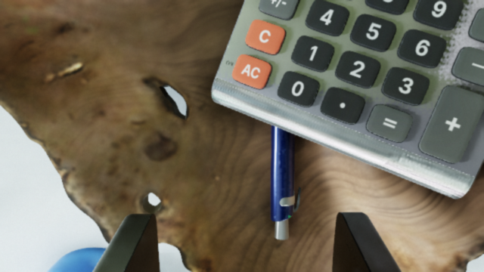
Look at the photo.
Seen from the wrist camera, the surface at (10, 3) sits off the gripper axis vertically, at 5.9 centimetres up.
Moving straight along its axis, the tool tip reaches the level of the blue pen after 7.2 centimetres.
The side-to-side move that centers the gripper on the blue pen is 1.6 centimetres right.
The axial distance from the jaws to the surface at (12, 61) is 7.1 centimetres.
